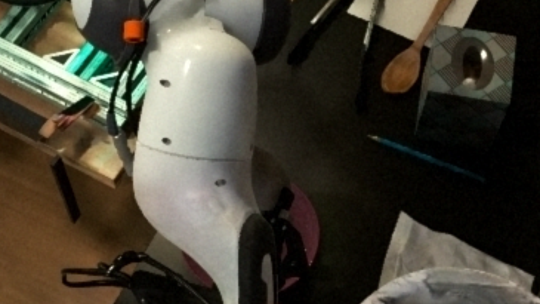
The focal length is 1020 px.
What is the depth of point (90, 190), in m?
2.18
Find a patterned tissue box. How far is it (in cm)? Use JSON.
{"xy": [454, 61], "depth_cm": 137.7}
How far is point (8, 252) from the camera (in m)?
2.11
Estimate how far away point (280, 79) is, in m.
1.50
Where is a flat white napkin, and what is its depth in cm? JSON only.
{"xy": [409, 9], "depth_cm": 156.9}
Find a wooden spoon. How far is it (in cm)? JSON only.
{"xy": [403, 79], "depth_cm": 150.8}
